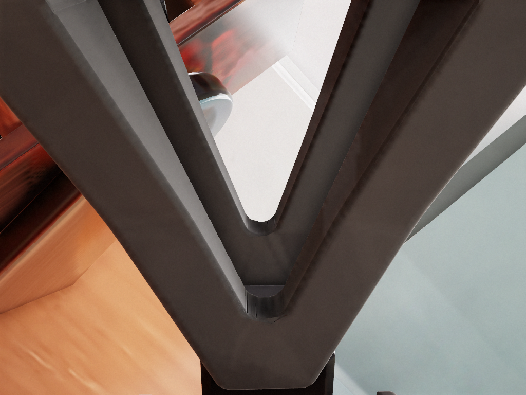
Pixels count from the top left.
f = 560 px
the spot at (x=156, y=369) side relative to gripper (left/right): left
the spot at (x=329, y=181) side relative to gripper (left/right): right
vertical gripper jog to the spot at (x=329, y=181) in wrist frame: 0.04 m up
gripper line to the spot at (x=305, y=204), vertical (wrist cam): 0.04 m up
